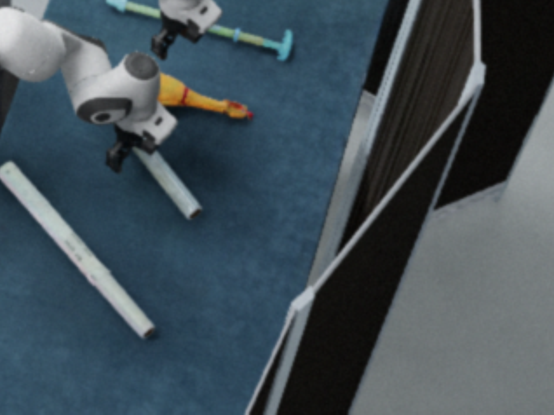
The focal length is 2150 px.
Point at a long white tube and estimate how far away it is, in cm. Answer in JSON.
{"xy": [114, 290], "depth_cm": 439.4}
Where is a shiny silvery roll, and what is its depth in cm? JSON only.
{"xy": [176, 196], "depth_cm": 452.7}
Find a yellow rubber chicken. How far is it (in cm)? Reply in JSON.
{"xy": [169, 91], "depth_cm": 464.0}
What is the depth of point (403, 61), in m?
4.397
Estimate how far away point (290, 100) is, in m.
4.712
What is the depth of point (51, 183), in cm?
455.7
